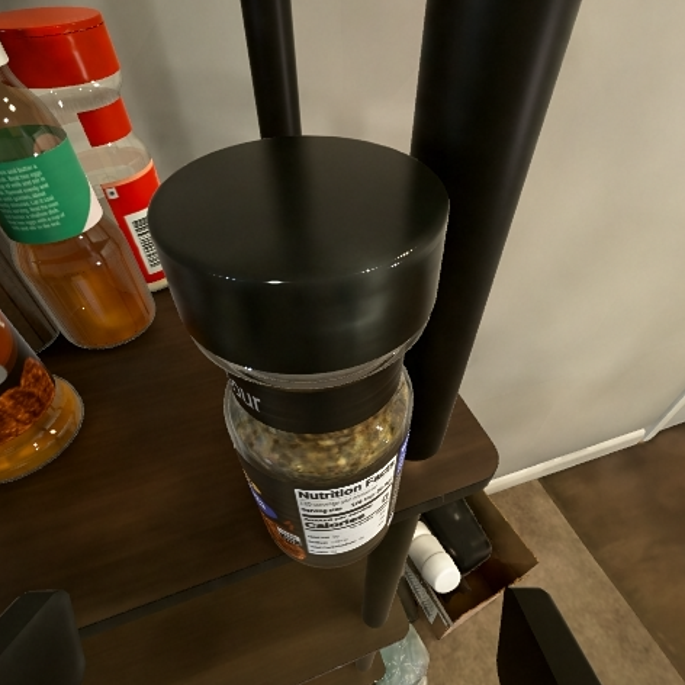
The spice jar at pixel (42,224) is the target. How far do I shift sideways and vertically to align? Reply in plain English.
120 mm left and 76 mm up to line up with the spice jar at pixel (42,224).

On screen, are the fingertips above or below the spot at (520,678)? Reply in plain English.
The fingertips appear above the spot at (520,678) in the picture.

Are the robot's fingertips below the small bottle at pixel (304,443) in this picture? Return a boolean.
True.

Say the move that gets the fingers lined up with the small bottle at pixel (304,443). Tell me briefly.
Slide 0 mm right and 23 mm up.

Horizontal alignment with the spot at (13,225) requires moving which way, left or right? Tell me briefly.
Easy: left.

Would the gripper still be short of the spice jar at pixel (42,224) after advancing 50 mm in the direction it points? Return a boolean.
true

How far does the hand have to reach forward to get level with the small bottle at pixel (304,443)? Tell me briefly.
Roughly 19 mm.

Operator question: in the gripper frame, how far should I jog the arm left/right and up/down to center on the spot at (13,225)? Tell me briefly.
It's 131 mm left and 75 mm up.

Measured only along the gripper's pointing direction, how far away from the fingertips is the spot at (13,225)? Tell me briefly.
About 121 mm.

